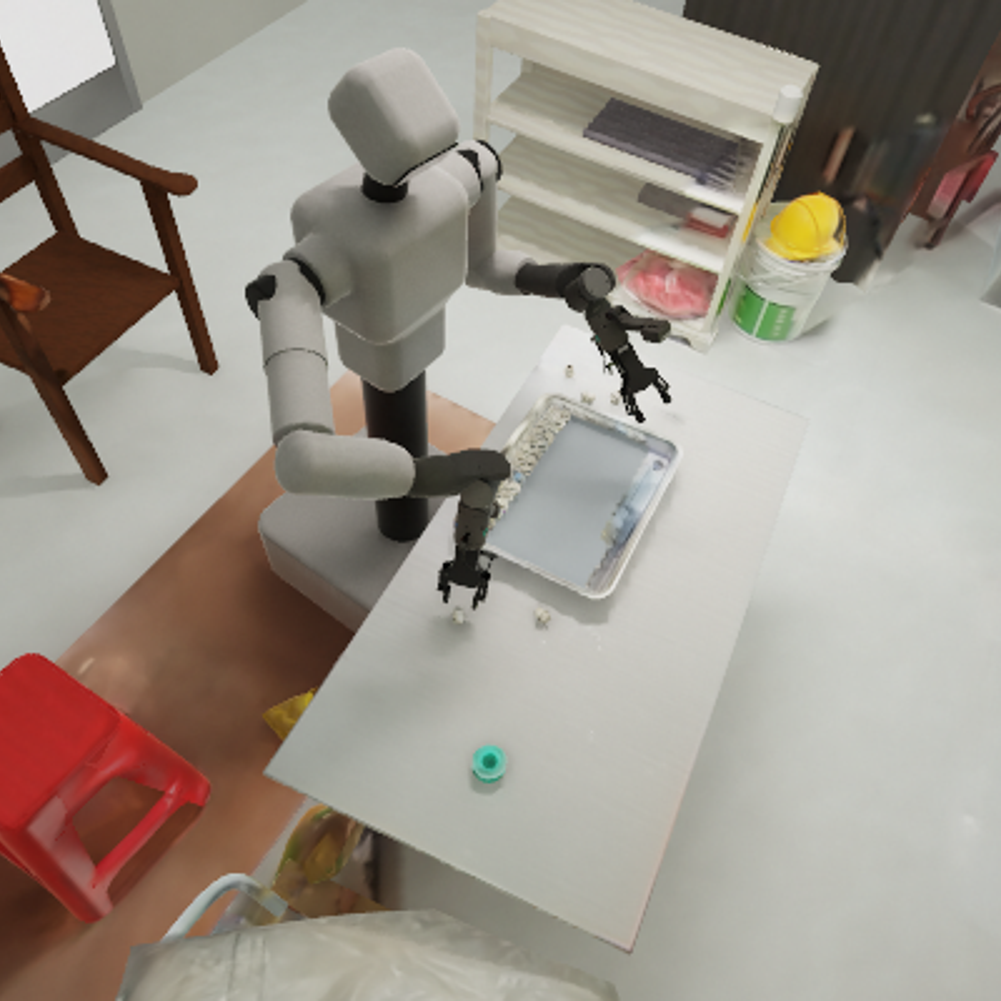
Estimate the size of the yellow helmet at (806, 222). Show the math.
Real size ~ 24.0 cm
Edge pixels: (788, 204), (839, 255)
Apparent size = sqrt((839 - 788)**2 + (255 - 204)**2) = 72 px
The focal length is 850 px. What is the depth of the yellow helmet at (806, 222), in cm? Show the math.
Distance = focal length * real size / apparent size = 850 * 24.0 / 72 = 283.3 cm
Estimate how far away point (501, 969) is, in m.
1.323
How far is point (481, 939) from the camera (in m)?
1.377
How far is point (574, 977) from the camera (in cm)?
132.5
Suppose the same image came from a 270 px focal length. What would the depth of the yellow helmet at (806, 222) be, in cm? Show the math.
Distance = focal length * real size / apparent size = 270 * 24.0 / 72 = 90.0 cm
